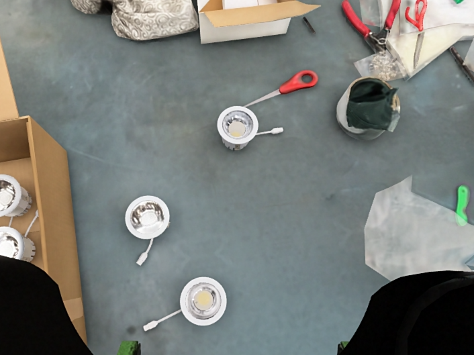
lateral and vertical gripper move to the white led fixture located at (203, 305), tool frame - Left: 1 inch; down: 7 inches
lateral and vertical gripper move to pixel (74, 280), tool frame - Left: 9 inches, then down: 5 inches
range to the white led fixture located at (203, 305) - 19 inches
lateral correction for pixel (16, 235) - Left
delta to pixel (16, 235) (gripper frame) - Left: 12 inches, then down: 3 inches, then forward: 13 inches
